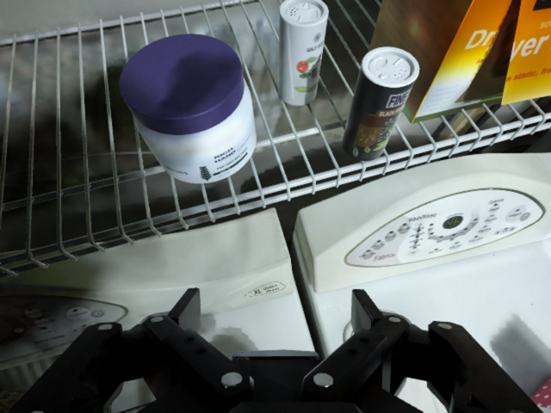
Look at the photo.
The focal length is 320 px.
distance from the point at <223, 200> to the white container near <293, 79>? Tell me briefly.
~13.3 centimetres
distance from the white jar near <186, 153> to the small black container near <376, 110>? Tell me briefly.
~14.9 centimetres
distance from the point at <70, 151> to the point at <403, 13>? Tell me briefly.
~60.0 centimetres
